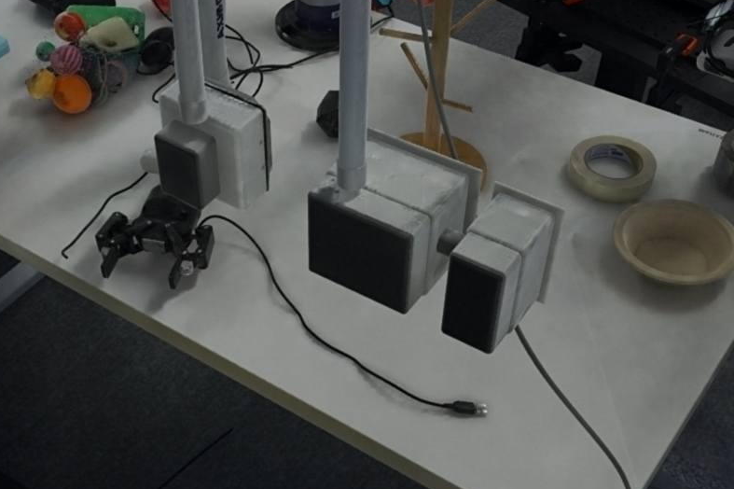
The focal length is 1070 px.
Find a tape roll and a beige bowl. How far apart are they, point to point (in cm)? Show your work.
Tape roll: pixel (589, 179), depth ≈ 146.6 cm
Beige bowl: pixel (660, 244), depth ≈ 140.6 cm
Difference in the image plane ≈ 12.0 cm
Depth difference = 146.6 - 140.6 = 6.0 cm
Distance = √(difference in the image plane² + depth difference²) = √(12.0² + 6.0²) = 13.4 cm
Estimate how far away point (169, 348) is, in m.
2.32
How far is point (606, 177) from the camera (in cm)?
146.6
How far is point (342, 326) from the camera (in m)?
1.34
